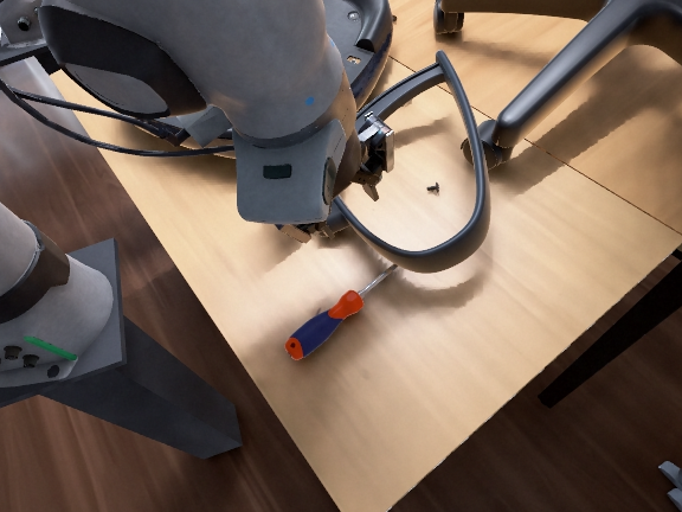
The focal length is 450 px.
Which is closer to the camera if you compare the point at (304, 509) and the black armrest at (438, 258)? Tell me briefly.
The black armrest at (438, 258) is nearer.

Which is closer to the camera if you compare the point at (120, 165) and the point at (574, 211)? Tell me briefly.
The point at (574, 211) is nearer.

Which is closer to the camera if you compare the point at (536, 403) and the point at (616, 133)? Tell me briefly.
The point at (616, 133) is nearer.

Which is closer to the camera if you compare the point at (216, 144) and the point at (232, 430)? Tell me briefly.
The point at (216, 144) is nearer.

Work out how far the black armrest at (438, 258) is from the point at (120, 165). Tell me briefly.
Just about 547 mm.

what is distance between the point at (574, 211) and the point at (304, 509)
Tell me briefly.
roughly 933 mm

